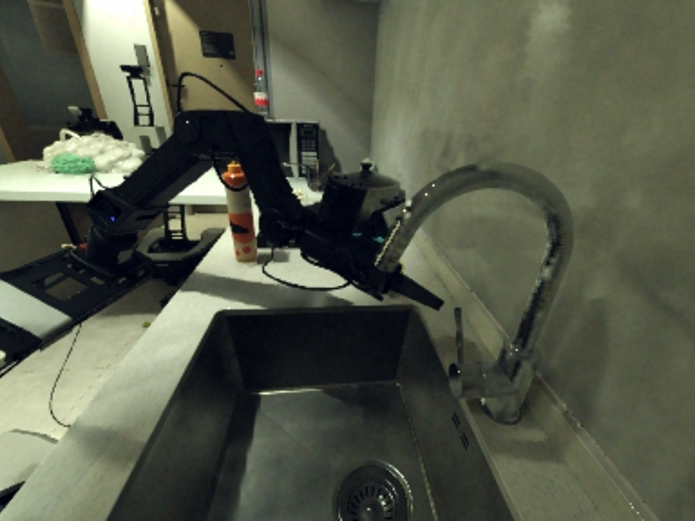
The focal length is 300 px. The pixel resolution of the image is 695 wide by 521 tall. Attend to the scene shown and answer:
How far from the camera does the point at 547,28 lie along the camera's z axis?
0.37 m

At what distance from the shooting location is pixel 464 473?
0.40 meters

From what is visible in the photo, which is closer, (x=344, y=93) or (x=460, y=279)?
(x=460, y=279)

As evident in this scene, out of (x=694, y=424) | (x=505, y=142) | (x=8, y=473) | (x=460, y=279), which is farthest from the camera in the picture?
(x=8, y=473)

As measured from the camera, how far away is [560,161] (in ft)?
1.16

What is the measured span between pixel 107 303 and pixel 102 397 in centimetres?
29.4

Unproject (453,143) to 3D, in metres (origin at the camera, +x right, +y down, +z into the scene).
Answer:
(0.247, -0.267, 0.664)

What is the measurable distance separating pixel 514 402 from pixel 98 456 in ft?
1.60

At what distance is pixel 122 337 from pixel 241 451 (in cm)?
156.5

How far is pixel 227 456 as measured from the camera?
0.55m

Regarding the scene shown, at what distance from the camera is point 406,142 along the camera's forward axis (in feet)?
3.45

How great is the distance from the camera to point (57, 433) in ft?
4.08

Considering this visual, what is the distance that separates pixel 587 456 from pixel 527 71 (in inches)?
19.64

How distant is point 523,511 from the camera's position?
0.29 meters

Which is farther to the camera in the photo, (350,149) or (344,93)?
(350,149)

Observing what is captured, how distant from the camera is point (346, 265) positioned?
0.40 m

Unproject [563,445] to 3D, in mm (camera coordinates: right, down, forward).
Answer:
(259, 220, 336)
